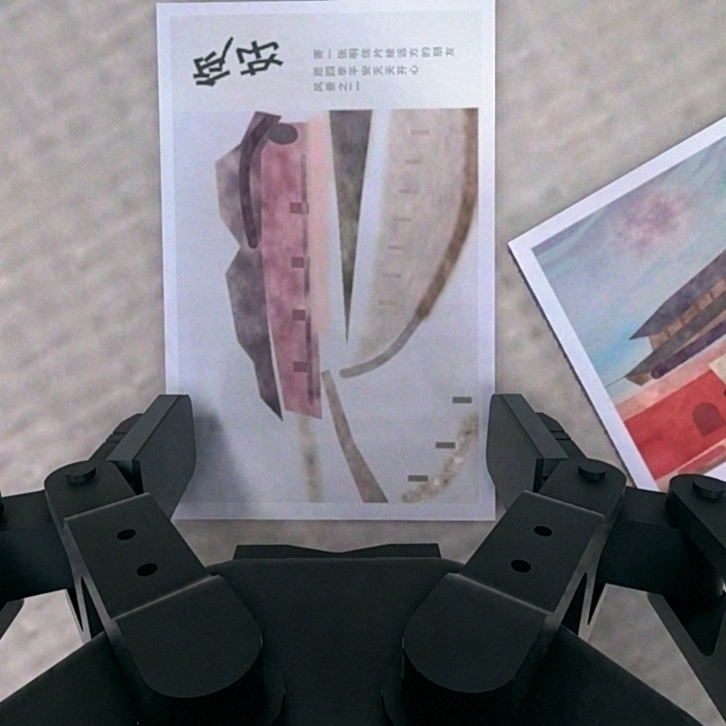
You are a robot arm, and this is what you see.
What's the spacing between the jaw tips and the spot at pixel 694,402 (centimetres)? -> About 9.9 cm.
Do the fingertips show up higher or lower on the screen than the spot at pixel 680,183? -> Lower.
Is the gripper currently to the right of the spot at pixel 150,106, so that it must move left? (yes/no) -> Yes.
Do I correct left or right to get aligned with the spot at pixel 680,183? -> Right.
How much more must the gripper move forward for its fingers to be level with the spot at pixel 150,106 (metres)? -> About 0.032 m.
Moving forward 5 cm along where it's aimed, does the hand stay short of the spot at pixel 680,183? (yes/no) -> No.
